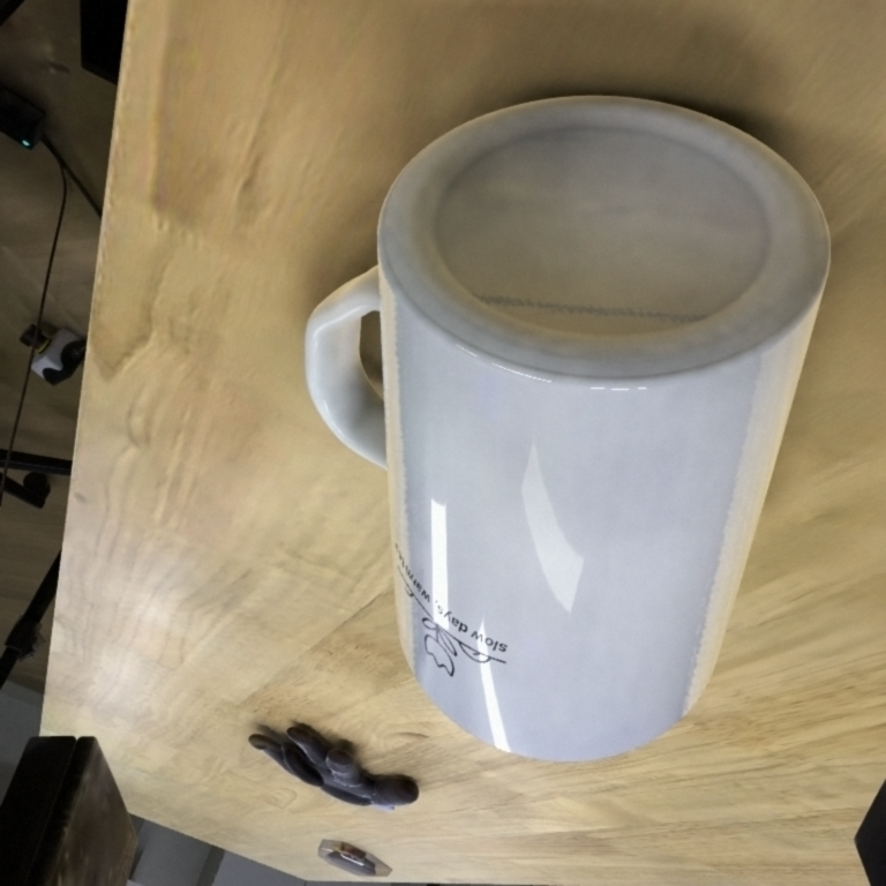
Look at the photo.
Input: Can you tell me the distance from the gripper's fingers to the white mug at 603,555?
Output: 4 cm.
Input: The gripper must shift which way to line up with the point at 862,468, left or right?
Output: Right.
Input: How much do the fingers need to go left or right to get in line with the point at 832,584?
Output: Right by 11 cm.
Input: How far does the TCP still need to travel forward to reach the level of the point at 369,627?
Output: 21 cm.
Input: What is the lateral distance, with direction, from the gripper tips to the point at 369,627?
Output: Left by 4 cm.
